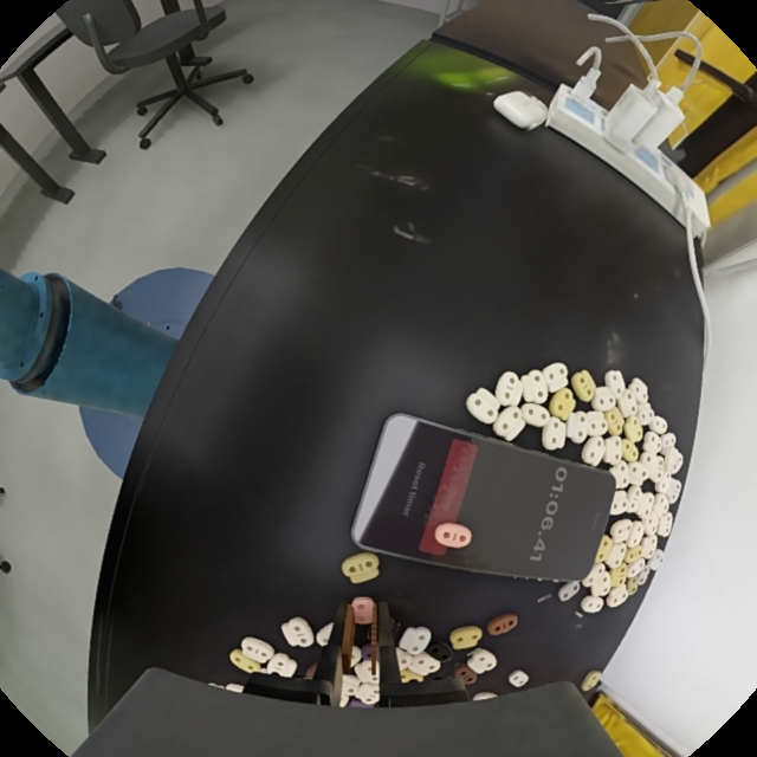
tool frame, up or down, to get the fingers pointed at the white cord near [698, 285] Up.
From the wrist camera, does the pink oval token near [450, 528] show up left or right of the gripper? Right.
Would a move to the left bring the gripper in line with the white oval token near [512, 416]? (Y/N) N.
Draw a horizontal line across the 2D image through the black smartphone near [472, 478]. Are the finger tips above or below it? Below.
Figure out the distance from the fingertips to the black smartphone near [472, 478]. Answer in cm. Around 9.1 cm.
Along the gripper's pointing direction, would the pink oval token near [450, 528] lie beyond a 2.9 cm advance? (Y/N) N.
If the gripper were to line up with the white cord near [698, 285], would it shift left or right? Right.
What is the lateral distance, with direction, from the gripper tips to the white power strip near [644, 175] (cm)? Right 27.3 cm.
